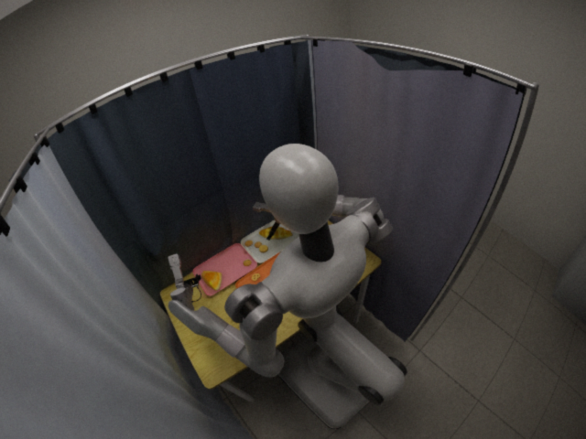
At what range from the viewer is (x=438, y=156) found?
30.21 inches

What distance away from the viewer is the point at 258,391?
1.476 m

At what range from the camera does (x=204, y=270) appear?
1.327 metres

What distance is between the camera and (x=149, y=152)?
874mm

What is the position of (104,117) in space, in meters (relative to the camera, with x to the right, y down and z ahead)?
(-0.636, -0.345, 0.697)

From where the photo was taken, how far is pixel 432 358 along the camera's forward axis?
1.482 m

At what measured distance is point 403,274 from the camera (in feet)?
3.994

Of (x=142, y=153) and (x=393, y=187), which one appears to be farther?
(x=393, y=187)

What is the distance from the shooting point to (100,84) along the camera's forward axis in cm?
143.5

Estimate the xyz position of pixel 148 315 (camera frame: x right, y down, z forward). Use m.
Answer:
(-0.566, 0.379, 0.892)

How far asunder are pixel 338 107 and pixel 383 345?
1.525 m

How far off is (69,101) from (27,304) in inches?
76.49

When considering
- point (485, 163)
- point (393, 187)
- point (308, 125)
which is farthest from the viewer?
point (308, 125)

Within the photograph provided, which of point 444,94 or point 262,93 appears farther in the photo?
point 262,93

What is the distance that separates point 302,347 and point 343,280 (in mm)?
984

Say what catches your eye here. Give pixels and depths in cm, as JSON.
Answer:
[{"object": "pink tray", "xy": [234, 272], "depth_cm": 130.4}]

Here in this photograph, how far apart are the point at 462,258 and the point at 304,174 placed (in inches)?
87.07

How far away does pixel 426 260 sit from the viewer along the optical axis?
1.032m
